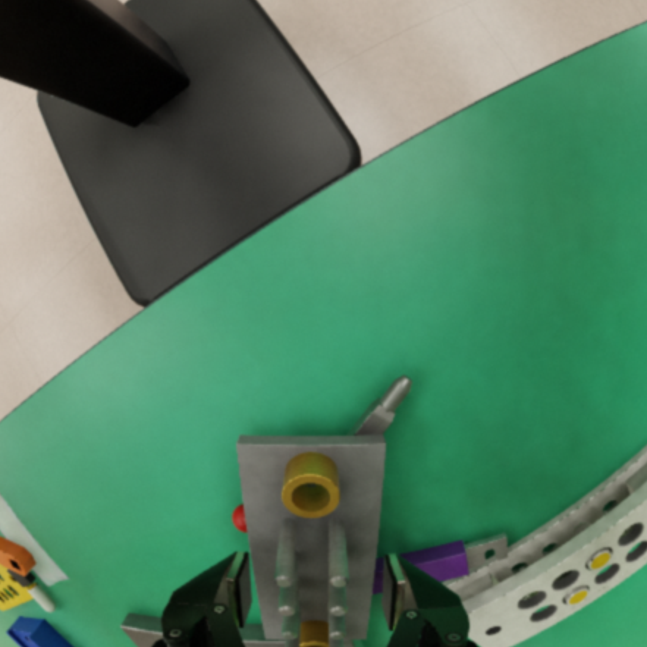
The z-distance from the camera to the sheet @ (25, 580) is 0.239 metres.
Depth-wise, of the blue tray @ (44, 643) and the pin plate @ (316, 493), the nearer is the pin plate.
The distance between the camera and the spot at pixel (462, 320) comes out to 0.165 metres.
